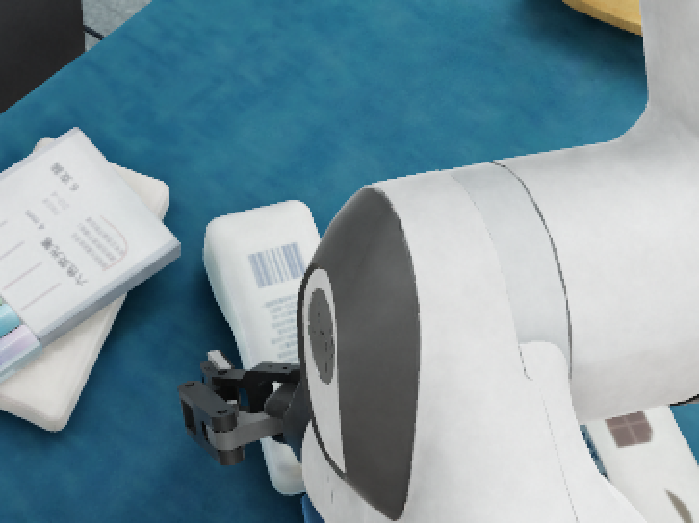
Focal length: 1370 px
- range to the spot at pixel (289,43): 87.2 cm.
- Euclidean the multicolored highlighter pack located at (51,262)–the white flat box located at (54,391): 7.0 cm.
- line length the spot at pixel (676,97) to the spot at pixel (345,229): 12.0 cm.
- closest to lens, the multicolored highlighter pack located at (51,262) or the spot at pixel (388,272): The spot at pixel (388,272).
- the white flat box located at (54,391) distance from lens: 72.6 cm.
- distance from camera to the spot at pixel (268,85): 85.5 cm.
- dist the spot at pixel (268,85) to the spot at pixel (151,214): 13.8 cm.
